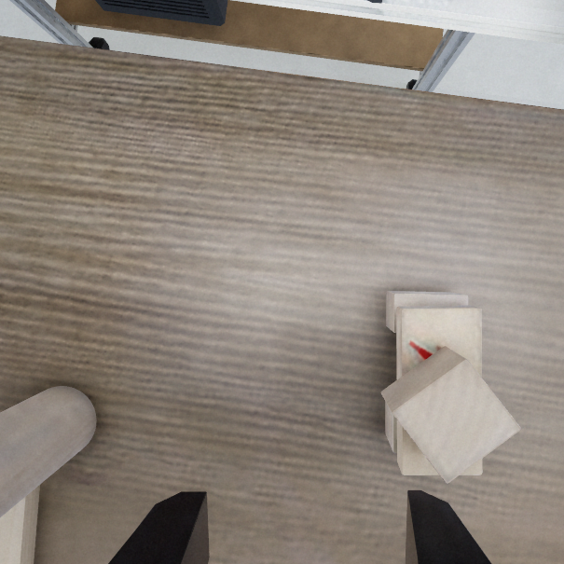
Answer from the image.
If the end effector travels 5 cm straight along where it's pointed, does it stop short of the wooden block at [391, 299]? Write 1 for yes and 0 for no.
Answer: 1
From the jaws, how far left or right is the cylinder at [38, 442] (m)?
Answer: 0.092 m left
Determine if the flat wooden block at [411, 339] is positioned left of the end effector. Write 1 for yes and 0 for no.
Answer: 0
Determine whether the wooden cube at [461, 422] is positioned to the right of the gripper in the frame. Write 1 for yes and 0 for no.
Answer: 1
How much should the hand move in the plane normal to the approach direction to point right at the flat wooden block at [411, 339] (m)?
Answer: 0.037 m right, then 0.027 m up
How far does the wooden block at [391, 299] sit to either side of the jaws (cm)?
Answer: 3.3 cm right
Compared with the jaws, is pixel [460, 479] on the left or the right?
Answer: right
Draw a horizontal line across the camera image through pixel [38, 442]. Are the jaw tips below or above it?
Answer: below
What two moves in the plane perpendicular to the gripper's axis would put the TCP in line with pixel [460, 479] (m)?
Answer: 0.065 m right, then 0.046 m down
